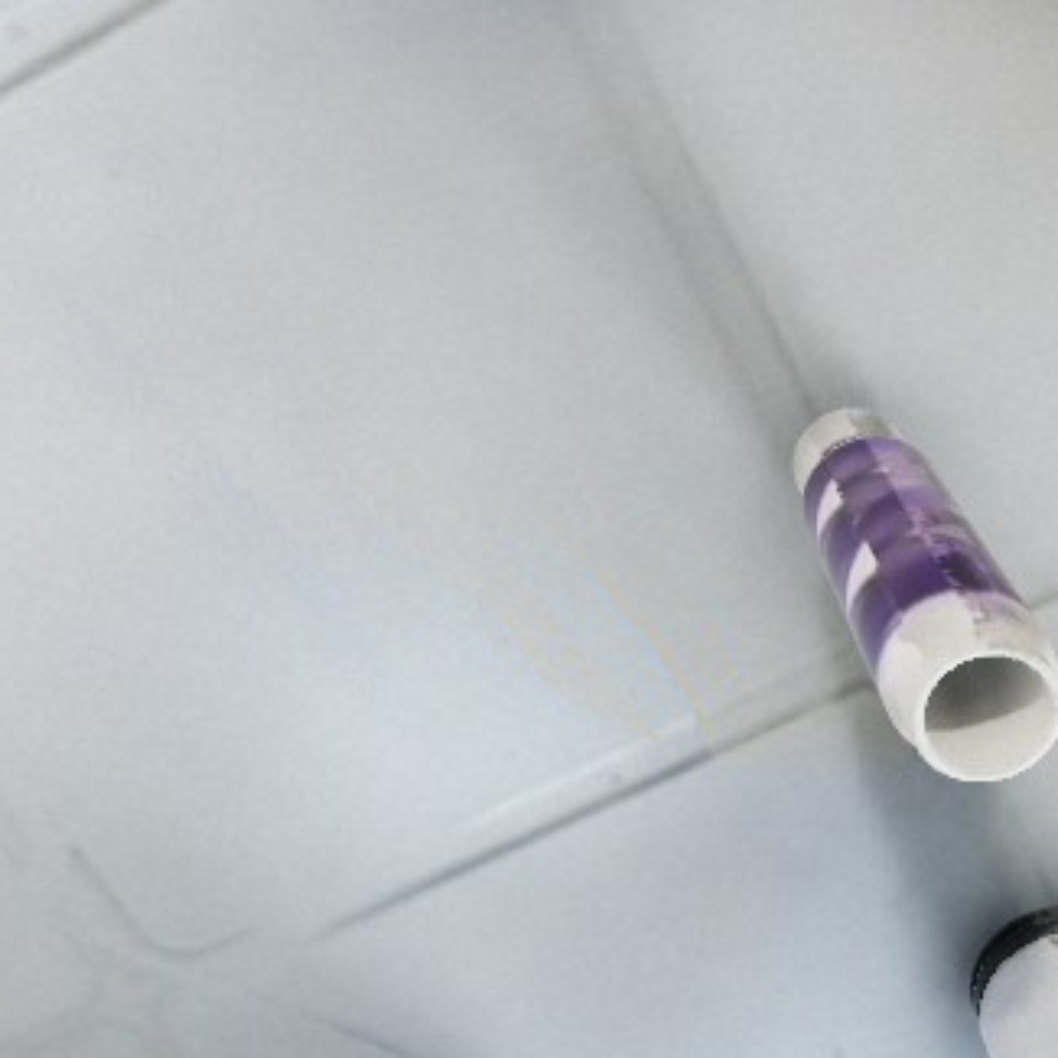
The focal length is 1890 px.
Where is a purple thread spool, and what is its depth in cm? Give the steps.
Pixel: (926, 551)
Edge pixels: (856, 637), (987, 550)
Span in pixels = sqrt((987 - 856)^2 + (637 - 550)^2) = 157 px
Physical span: about 1.2 cm
Depth = focal length * physical span / span in pixels = 1890 * 1.2 / 157 = 14.4 cm
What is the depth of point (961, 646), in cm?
13.6
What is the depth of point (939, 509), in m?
0.158
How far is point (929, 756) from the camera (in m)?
0.139
